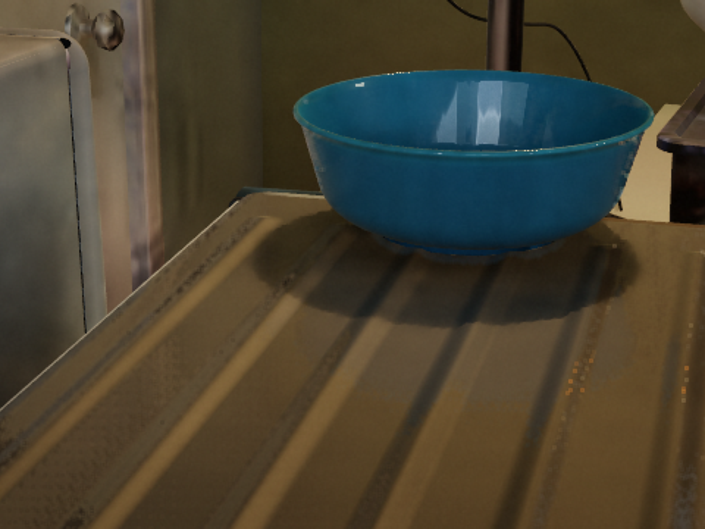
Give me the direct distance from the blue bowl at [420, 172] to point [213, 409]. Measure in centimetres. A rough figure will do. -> Approx. 11 centimetres.
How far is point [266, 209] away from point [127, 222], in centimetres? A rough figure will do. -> Approx. 174 centimetres.
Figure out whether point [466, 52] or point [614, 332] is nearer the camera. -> Point [614, 332].
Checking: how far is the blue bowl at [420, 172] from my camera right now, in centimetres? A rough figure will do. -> Approx. 44 centimetres.
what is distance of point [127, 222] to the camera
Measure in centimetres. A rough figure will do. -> Approx. 223 centimetres.
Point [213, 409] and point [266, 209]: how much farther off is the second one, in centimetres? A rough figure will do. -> Approx. 15 centimetres.
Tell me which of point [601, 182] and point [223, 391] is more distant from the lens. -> Point [601, 182].
